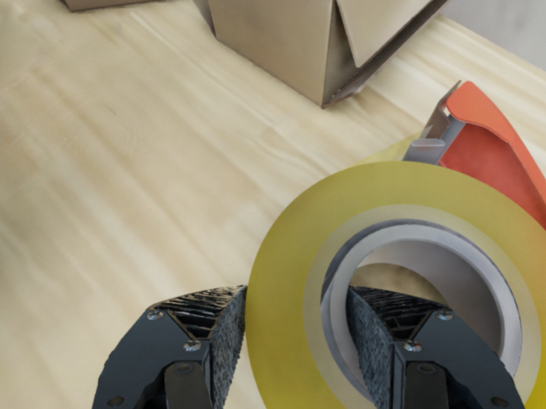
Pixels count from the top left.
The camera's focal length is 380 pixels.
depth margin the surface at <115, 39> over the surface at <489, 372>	24.6 centimeters
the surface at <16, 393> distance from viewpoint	21.1 centimeters
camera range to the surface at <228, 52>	31.6 centimeters
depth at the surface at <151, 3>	34.7 centimeters
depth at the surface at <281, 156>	27.0 centimeters
